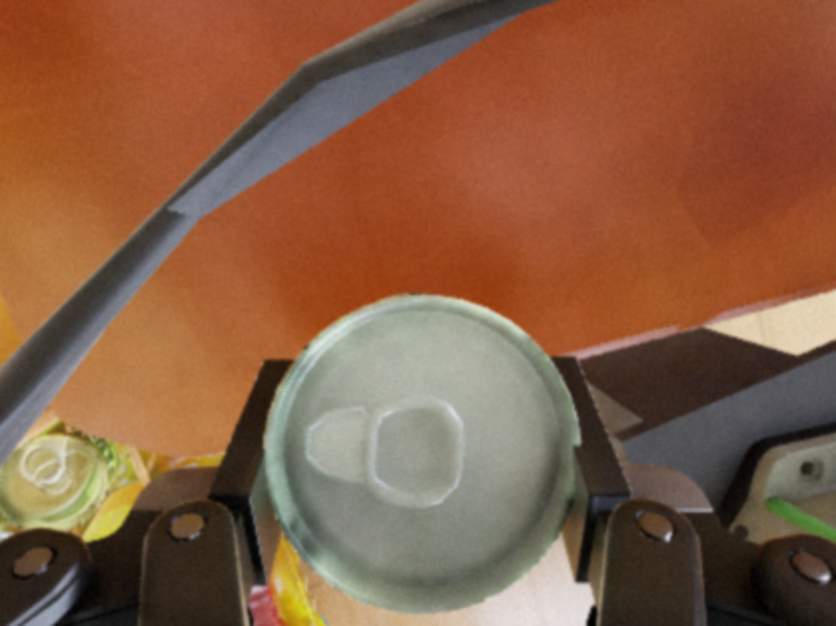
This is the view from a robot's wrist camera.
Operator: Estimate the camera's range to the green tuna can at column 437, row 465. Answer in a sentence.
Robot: The scene depth at the green tuna can at column 437, row 465 is 4.0 inches.
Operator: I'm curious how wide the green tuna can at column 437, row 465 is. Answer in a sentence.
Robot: From the image, the width of the green tuna can at column 437, row 465 is estimated at 2.1 inches.
